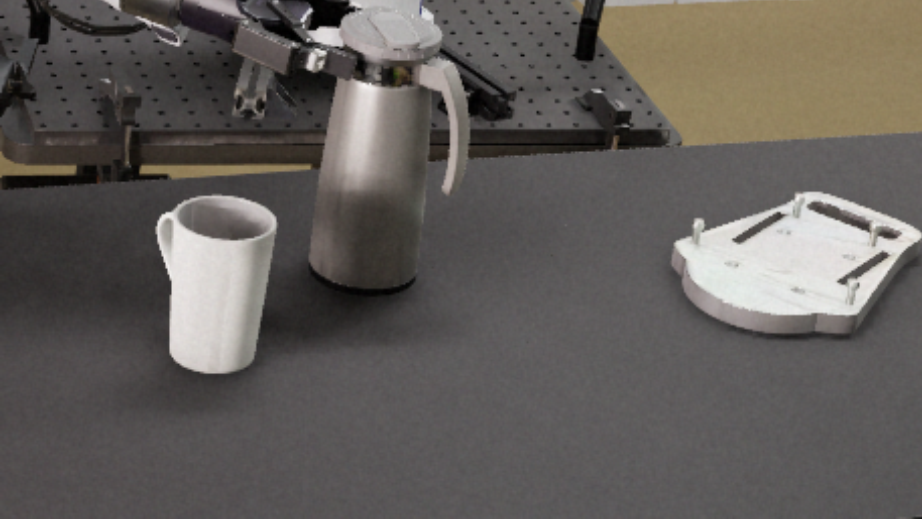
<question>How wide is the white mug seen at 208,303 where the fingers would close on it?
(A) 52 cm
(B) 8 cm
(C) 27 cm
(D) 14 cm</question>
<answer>(B)</answer>
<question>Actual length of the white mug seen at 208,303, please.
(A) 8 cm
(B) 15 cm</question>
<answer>(B)</answer>
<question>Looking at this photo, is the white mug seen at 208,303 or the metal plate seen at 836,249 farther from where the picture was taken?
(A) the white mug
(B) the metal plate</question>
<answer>(B)</answer>
